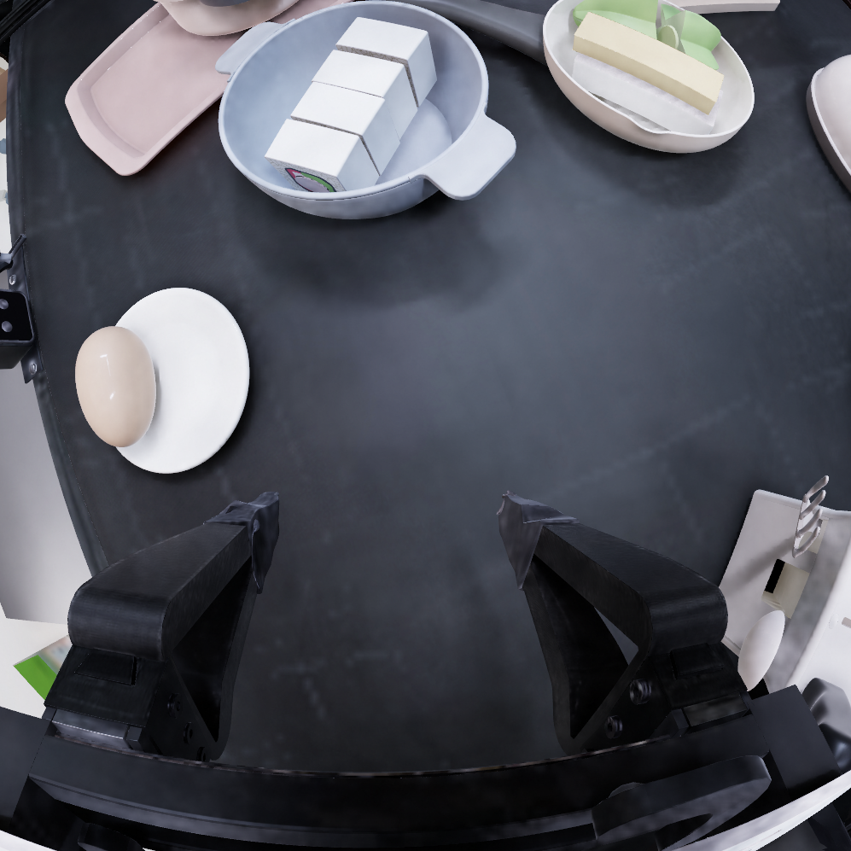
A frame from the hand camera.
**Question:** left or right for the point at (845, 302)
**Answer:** Right

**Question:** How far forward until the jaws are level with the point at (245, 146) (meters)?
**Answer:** Roughly 0.12 m

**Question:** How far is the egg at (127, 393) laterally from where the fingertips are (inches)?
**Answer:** 5 in to the left

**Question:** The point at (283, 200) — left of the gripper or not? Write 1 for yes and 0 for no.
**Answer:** 1

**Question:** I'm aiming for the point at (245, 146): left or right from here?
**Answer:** Left

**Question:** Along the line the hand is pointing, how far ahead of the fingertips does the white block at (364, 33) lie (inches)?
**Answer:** Roughly 4 in

